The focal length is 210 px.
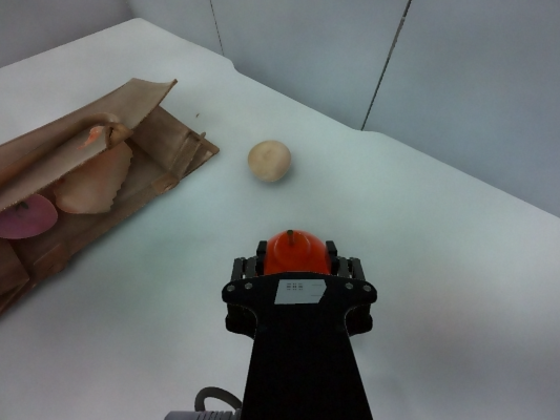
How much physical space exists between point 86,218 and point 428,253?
475mm

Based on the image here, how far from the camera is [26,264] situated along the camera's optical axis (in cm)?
28.3

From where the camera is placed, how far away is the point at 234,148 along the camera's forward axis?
0.375 meters

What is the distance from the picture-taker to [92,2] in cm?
59.6

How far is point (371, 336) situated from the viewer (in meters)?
0.226

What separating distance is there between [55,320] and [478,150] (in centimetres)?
59.5

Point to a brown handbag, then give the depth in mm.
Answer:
(22, 168), 286 mm

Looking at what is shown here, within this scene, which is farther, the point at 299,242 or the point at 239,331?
the point at 299,242

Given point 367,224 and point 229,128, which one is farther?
point 229,128

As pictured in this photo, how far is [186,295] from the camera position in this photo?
0.853 ft

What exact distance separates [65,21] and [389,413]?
1.027 meters

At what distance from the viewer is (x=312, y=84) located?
409 mm

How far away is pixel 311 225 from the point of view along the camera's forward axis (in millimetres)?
296

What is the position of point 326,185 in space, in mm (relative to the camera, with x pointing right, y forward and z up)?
(77, 328, 39)

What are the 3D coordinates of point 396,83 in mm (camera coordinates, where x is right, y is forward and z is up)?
(180, 307, 192)

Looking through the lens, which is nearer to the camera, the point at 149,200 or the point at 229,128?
the point at 149,200

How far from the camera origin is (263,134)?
15.32 inches

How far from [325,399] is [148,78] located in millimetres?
638
